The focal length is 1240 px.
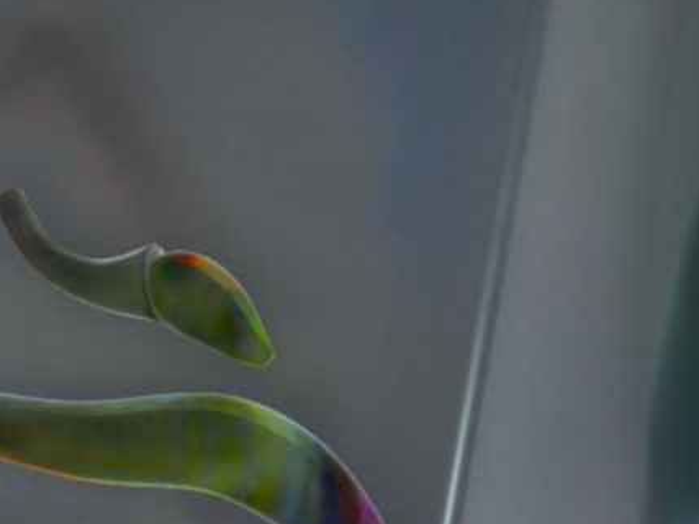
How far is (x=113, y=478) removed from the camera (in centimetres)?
21.4

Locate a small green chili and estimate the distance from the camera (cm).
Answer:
[180,285], 20.9 cm

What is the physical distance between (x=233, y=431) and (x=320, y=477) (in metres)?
0.017

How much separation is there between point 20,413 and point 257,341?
43 mm

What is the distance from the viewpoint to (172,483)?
21.3 cm

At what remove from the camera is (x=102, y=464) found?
0.212 meters

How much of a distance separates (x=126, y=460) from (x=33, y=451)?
0.65 inches

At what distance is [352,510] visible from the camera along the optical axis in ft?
0.691

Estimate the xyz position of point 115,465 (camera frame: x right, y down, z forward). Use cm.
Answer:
(-4.0, 3.5, 21.1)

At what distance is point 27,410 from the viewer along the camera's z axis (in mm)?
215

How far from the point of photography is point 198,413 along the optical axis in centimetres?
21.0

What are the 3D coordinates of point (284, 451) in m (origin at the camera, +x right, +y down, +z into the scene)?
(-0.011, 0.032, 0.209)

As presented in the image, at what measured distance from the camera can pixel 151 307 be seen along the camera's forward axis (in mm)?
212

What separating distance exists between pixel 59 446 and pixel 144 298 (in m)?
0.029

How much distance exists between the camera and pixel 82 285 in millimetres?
215
